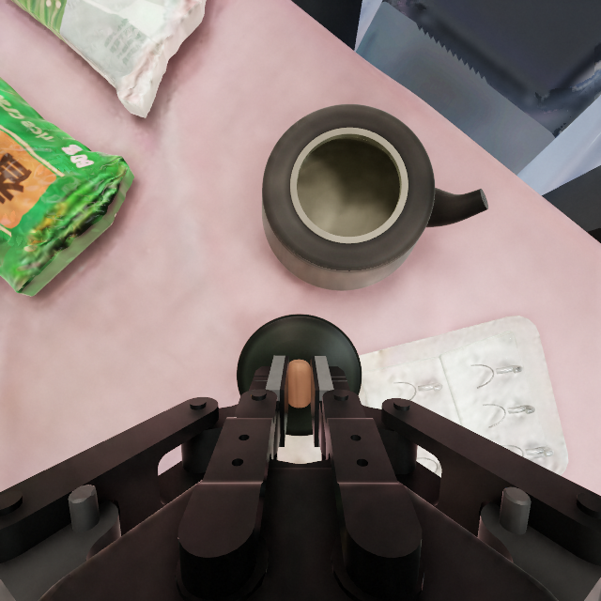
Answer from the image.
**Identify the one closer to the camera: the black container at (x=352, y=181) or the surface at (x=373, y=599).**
the surface at (x=373, y=599)

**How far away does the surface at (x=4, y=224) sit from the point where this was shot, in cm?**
20.5 cm

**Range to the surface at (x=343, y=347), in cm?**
16.2 cm

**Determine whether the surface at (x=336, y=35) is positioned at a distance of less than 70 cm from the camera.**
yes

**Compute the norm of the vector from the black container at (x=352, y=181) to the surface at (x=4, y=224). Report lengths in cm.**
21.1 cm

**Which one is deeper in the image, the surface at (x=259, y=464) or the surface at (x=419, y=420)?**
the surface at (x=419, y=420)

